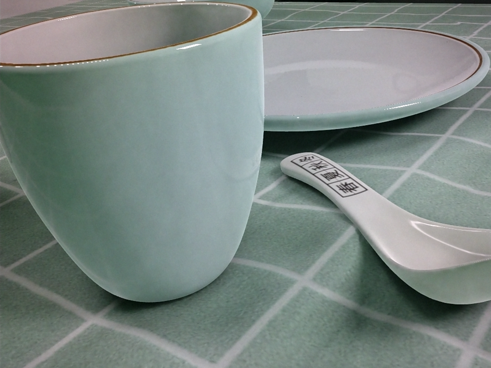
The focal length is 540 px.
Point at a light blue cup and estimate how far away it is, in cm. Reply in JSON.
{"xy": [180, 124], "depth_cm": 11.6}
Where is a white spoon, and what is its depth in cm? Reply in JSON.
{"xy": [436, 252], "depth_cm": 15.8}
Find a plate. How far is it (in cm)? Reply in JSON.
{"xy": [399, 57], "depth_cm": 33.2}
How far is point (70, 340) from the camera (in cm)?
14.6
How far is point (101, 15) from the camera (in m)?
0.167
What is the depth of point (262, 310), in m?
0.141
